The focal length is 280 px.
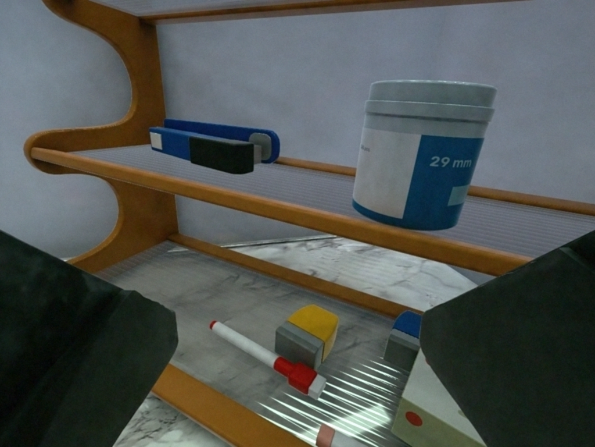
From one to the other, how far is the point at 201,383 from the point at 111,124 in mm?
283

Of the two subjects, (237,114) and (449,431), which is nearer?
(449,431)

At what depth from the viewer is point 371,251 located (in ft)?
1.499

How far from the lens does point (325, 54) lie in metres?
0.412

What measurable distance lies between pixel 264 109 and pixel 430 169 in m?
0.338

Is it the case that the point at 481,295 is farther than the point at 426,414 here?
No

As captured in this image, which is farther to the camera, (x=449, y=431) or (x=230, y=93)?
(x=230, y=93)

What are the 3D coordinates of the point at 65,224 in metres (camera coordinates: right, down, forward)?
(-0.328, 0.002, 0.392)

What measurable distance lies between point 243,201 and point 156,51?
0.943ft

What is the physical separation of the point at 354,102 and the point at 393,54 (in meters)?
0.094

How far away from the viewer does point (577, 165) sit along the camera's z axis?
0.996ft

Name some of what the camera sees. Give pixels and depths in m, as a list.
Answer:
- marker [266,359]: 0.219 m
- jar [433,179]: 0.134 m

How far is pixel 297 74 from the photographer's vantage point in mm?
410

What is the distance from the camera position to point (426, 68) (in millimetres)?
473

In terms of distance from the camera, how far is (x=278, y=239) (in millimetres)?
509

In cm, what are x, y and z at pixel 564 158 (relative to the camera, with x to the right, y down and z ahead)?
(30.1, -7.4, 31.4)

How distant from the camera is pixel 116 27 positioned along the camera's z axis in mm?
285

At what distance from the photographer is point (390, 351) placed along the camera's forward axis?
22.7cm
